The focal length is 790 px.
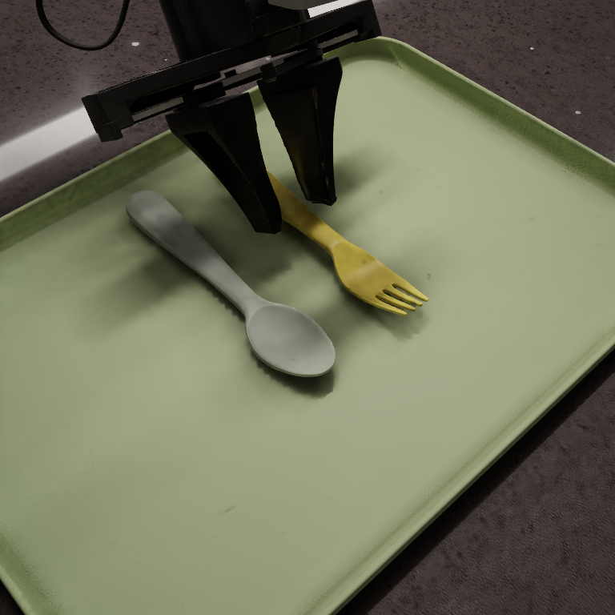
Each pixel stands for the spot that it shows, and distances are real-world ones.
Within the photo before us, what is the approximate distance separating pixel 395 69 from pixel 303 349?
0.242 m

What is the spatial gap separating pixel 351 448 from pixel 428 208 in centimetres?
15.9

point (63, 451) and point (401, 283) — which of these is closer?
point (63, 451)

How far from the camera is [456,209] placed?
44.3cm

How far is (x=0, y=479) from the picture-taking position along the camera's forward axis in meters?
0.334

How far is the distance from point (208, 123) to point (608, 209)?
0.232 metres

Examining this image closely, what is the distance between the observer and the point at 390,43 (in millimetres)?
525

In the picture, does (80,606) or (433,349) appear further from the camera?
(433,349)

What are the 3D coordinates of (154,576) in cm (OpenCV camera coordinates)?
(-6.0, 10.5, 30.9)

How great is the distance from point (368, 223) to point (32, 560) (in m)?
0.237

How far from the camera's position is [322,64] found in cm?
38.1

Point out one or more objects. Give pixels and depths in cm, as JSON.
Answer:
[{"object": "yellow fork", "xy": [347, 260], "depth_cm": 40.7}, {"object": "spoon", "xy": [299, 334], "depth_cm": 38.0}]

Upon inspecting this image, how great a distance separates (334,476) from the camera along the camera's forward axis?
33.8cm

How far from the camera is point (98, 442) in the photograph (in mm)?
346

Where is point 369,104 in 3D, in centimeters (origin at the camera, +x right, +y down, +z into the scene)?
(3.9, -12.8, 50.1)

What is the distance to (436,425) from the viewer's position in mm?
354

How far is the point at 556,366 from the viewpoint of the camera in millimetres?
376
